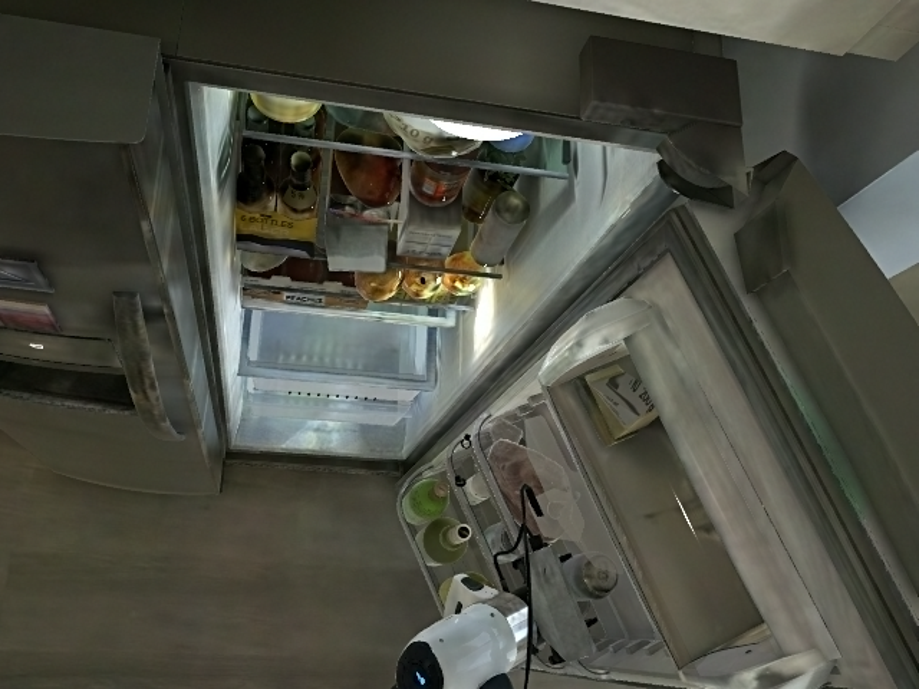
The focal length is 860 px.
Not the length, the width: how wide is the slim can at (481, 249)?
That'd be about 0.05 m.
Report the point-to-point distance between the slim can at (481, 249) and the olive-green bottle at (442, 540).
0.53 m
